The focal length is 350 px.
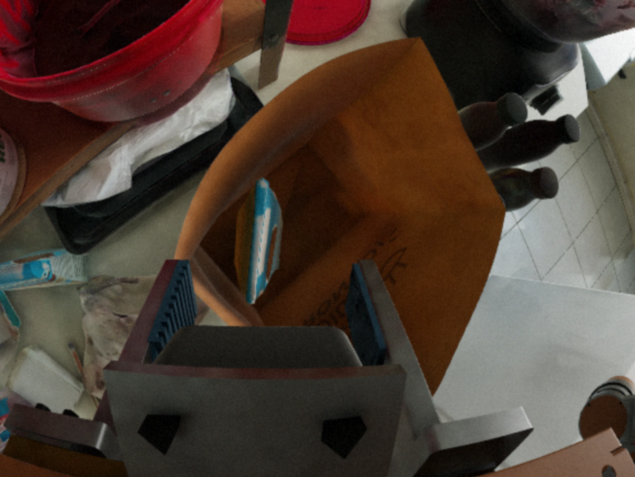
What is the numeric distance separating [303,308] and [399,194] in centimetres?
14.8

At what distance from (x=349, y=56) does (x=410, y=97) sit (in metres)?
0.06

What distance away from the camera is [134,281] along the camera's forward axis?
1.112 feet

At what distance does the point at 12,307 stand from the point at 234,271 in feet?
1.09

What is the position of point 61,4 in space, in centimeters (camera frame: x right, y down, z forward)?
(-22.4, -21.9, 20.9)

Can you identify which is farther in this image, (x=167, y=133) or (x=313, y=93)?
(x=167, y=133)

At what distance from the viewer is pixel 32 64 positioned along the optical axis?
0.675 ft

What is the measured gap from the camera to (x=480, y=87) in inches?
16.21

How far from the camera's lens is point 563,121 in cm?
30.3

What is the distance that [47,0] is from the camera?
199 millimetres

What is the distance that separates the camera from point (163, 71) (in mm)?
204

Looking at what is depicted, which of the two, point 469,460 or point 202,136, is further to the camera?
point 202,136

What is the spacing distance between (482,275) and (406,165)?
0.332 ft

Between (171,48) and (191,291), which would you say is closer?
(191,291)

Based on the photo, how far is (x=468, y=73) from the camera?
1.360 feet

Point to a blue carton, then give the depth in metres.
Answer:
(11, 277), 0.241 metres

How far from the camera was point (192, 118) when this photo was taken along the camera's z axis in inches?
11.98

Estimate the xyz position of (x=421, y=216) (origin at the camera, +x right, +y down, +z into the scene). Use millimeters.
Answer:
(88, -18, 289)
